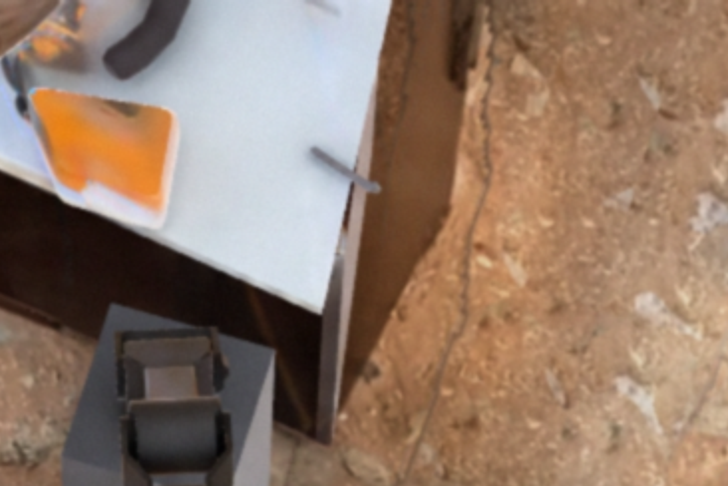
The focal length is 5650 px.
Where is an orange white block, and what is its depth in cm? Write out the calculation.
Pixel: (78, 142)
Edges: (42, 148), (173, 170)
Span in pixels = sqrt((173 - 42)**2 + (170 - 148)**2) = 133 px
True span ~ 11.8 cm
Distance = focal length * true span / span in pixels = 5650 * 11.8 / 133 = 501.3 cm
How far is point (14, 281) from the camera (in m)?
5.54
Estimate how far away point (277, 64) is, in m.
5.10
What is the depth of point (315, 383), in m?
5.51
